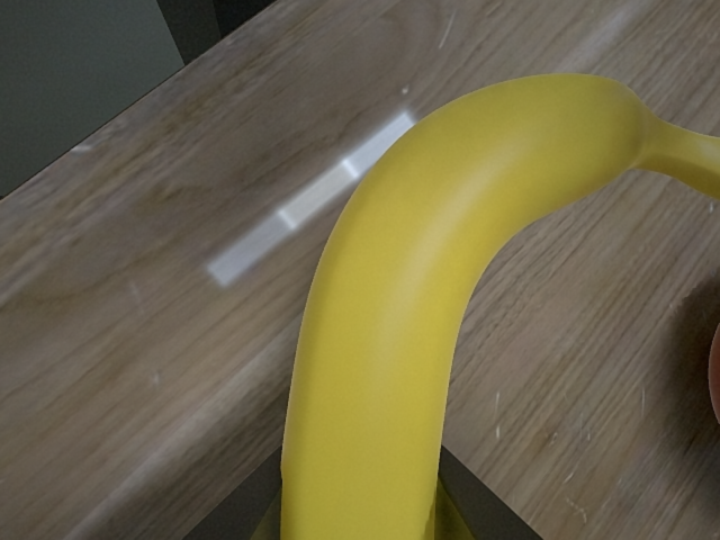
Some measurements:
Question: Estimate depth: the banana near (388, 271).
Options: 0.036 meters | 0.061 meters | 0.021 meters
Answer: 0.061 meters

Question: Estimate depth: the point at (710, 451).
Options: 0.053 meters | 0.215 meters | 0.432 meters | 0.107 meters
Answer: 0.215 meters

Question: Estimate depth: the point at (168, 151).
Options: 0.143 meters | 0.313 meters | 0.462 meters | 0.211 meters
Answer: 0.143 meters

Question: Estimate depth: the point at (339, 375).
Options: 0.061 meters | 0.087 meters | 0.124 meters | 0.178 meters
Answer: 0.061 meters

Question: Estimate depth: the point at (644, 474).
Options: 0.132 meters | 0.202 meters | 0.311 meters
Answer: 0.202 meters

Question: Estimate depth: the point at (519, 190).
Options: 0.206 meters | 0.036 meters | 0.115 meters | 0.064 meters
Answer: 0.064 meters

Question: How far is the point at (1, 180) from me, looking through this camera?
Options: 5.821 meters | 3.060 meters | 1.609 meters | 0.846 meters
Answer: 0.846 meters

